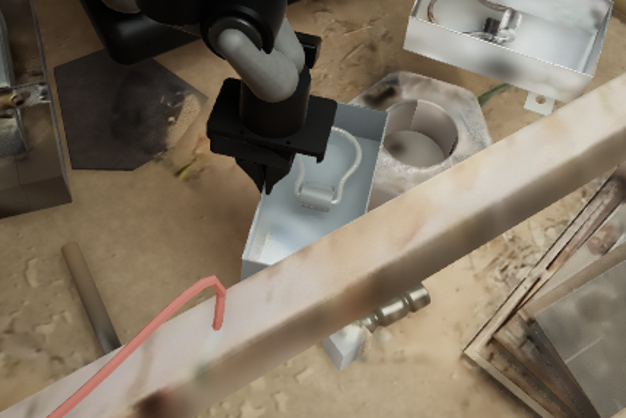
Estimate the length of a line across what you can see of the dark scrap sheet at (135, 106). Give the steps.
True span ≈ 16.8 cm
Edge pixels: (62, 120), (204, 93)
Span in the image = √((204 - 62)² + (120 - 93)²) = 145 px
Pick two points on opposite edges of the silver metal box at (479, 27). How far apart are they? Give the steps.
True span ≈ 19.4 cm
Edge pixels: (413, 7), (596, 64)
Span in the image = √((596 - 413)² + (64 - 7)²) = 192 px
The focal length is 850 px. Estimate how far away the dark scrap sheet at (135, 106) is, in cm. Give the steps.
Depth = focal length × true span / span in the image = 850 × 16.8 / 145 = 98.5 cm
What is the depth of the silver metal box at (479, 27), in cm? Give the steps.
Depth = focal length × true span / span in the image = 850 × 19.4 / 192 = 85.9 cm
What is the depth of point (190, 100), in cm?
101.2
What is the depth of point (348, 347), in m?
0.849
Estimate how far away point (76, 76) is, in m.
1.025
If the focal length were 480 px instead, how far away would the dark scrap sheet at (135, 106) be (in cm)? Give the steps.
Depth = focal length × true span / span in the image = 480 × 16.8 / 145 = 55.6 cm
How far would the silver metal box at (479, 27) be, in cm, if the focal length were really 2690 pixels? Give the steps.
Depth = focal length × true span / span in the image = 2690 × 19.4 / 192 = 271.8 cm
